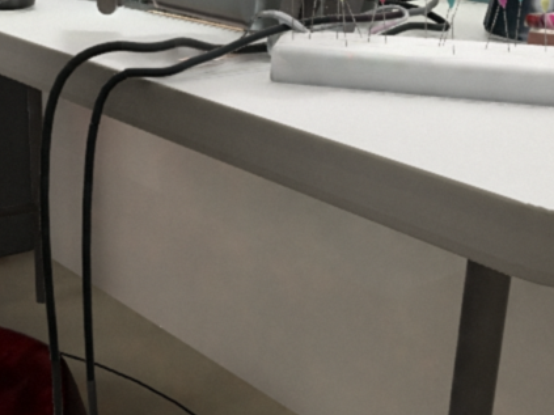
The distance between the lens and the white block pincushion at pixel (397,67) is 0.59 metres.
From where the picture was taken, point (233,346) is about 1.88 metres away.
The segment joining the black power cords at pixel (45,248) and the white block pincushion at pixel (397,67) has a length of 0.25 metres.
The actual distance between point (163,115) and point (540,324) is close to 0.87 metres.
The z-distance from the camera to point (218,236) is 1.86 metres.
In this photo, of the black power cords at pixel (45,248) and point (350,168), the more distant one is the black power cords at pixel (45,248).
From the viewpoint of this photo, point (163,115) is 0.59 metres away.
